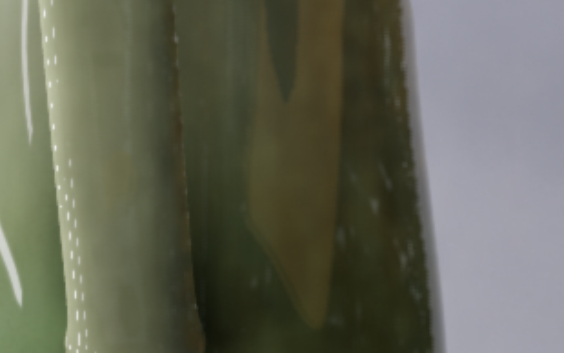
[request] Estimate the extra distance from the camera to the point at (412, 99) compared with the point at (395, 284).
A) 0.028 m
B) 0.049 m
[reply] A
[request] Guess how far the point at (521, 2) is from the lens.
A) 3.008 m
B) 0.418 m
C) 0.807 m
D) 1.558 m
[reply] C
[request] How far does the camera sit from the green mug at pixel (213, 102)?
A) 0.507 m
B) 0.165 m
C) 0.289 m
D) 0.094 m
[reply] B
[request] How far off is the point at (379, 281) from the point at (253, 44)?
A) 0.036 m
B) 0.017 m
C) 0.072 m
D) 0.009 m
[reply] A
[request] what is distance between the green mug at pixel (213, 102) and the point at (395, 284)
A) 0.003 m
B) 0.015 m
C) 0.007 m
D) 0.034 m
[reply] D
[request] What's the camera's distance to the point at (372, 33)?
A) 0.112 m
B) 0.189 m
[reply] B
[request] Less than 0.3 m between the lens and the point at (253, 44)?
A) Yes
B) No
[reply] A
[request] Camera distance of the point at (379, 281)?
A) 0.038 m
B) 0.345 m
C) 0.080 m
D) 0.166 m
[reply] D
